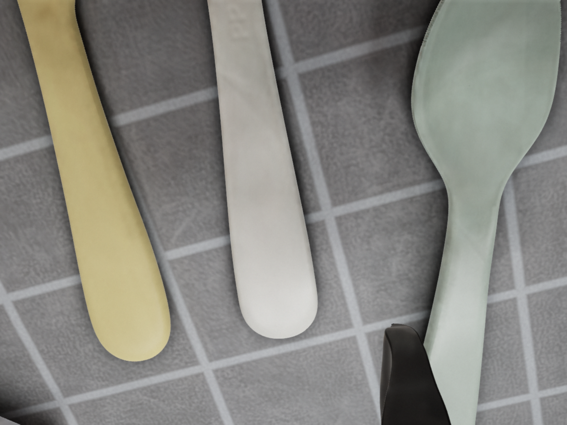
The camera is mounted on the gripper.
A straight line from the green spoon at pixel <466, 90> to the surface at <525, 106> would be 1.4 cm long.
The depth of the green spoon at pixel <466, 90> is 12.0 cm.
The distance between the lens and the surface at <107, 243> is 12.9 cm.
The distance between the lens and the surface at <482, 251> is 12.5 cm.
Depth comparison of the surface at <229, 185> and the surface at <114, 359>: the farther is the surface at <114, 359>.
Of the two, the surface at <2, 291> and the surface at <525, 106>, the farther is the surface at <2, 291>.
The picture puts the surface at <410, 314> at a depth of 14.7 cm.
